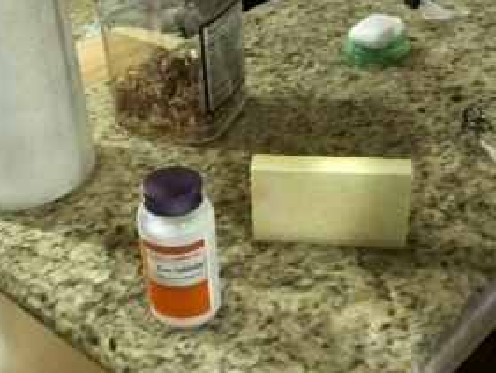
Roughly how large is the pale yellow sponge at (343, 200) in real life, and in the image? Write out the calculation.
Actual size: about 11.3 cm
Edges: (250, 195), (409, 204)
Size in pixels = sqrt((409 - 250)^2 + (204 - 195)^2) = 159 px
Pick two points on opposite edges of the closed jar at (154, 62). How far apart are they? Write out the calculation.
Actual size: about 13.2 cm
Edges: (107, 69), (243, 50)
Size in pixels = sqrt((243 - 107)^2 + (69 - 50)^2) = 137 px
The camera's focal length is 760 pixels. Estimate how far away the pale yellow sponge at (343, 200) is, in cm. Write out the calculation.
Distance from the camera = focal length * actual size / size in pixels = 760 * 11.3 / 159 = 54.0 cm
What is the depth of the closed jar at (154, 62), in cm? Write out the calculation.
Distance from the camera = focal length * actual size / size in pixels = 760 * 13.2 / 137 = 73.2 cm
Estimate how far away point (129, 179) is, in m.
0.688
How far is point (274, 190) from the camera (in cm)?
55.7
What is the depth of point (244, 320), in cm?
52.0
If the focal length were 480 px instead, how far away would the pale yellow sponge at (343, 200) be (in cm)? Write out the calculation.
Distance from the camera = focal length * actual size / size in pixels = 480 * 11.3 / 159 = 34.1 cm
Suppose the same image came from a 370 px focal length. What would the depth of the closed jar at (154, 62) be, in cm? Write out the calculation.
Distance from the camera = focal length * actual size / size in pixels = 370 * 13.2 / 137 = 35.6 cm
